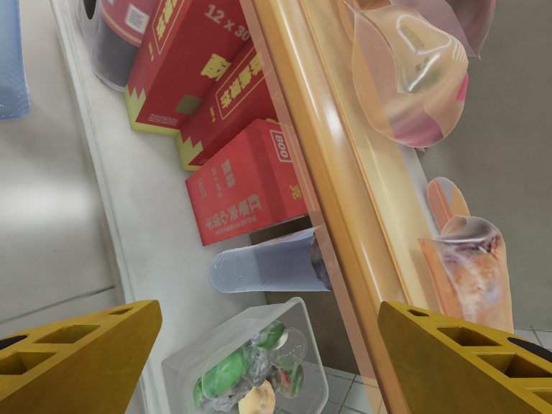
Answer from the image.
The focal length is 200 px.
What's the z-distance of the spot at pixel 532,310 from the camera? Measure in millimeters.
360 millimeters.
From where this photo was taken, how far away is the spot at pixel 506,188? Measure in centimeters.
36.1 centimeters.
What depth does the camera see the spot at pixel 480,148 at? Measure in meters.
0.375 meters.
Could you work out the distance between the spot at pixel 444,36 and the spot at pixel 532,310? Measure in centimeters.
51.0 centimeters.
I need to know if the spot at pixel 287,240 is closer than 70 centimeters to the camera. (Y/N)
Y.
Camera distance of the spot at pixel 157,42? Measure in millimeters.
248 millimeters.
